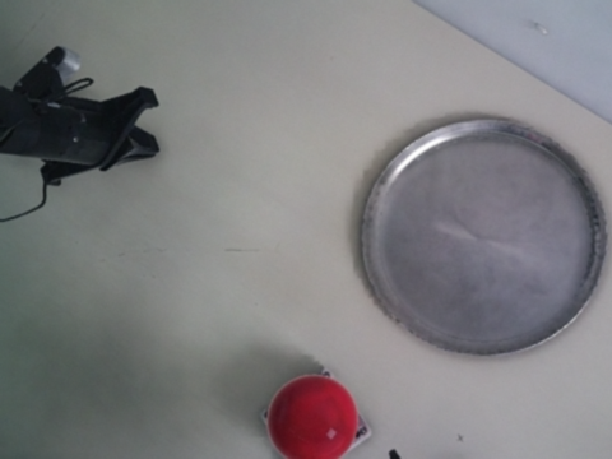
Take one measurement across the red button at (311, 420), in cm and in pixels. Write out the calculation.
Actual size ≈ 9.0 cm
Opposite edges: (273, 443), (352, 397)
Size in the image = √((352 − 273)² + (443 − 397)²) = 91 px
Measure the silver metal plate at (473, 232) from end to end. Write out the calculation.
Actual size ≈ 26.2 cm
Opposite edges: (362, 237), (608, 237)
Size in the image = 608 − 362 = 246 px
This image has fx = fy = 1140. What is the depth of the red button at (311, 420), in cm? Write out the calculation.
Distance from the camera = focal length × actual size / size in the image = 1140 × 9.0 / 91 = 112.7 cm
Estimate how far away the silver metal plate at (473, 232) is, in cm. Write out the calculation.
Distance from the camera = focal length × actual size / size in the image = 1140 × 26.2 / 246 = 121.4 cm
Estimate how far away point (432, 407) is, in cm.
118.0
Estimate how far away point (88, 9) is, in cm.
133.2
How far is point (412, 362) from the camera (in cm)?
119.4
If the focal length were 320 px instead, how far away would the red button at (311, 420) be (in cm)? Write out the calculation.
Distance from the camera = focal length × actual size / size in the image = 320 × 9.0 / 91 = 31.6 cm
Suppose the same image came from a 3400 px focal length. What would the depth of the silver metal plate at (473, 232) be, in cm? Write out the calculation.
Distance from the camera = focal length × actual size / size in the image = 3400 × 26.2 / 246 = 362.1 cm
